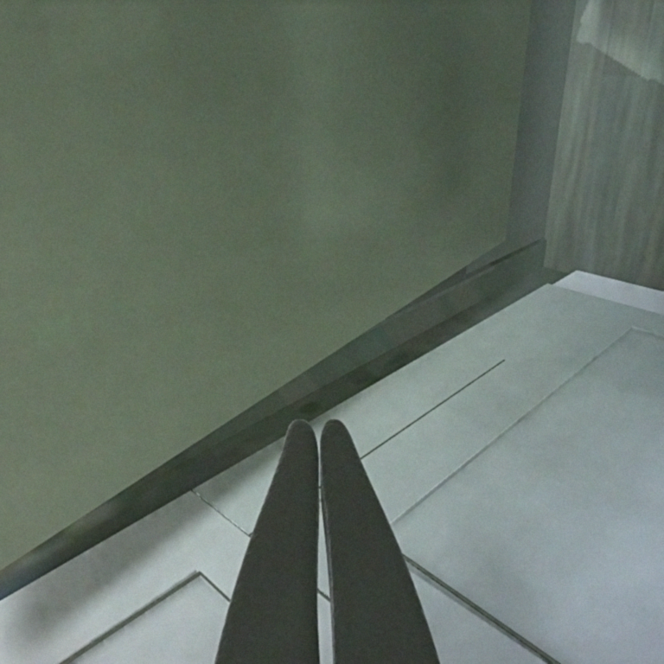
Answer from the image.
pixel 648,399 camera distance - 0.580 m
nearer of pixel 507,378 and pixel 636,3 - pixel 507,378
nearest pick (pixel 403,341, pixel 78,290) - pixel 78,290
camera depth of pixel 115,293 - 0.314 m
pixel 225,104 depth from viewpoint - 0.340 m
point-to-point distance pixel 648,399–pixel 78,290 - 0.502 m
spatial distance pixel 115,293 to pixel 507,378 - 0.410 m
